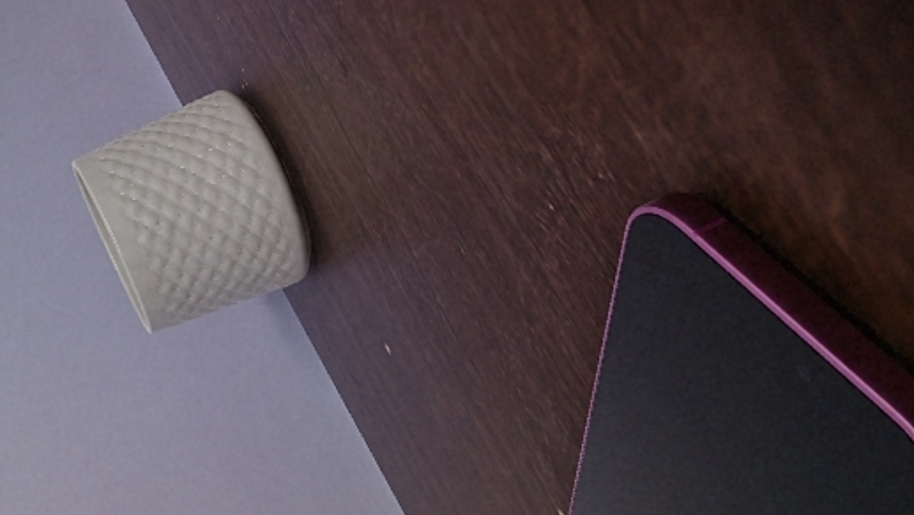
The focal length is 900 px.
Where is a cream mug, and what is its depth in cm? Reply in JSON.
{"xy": [188, 188], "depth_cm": 39.8}
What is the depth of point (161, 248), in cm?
39.6
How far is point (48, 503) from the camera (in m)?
0.53
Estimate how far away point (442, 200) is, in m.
0.27
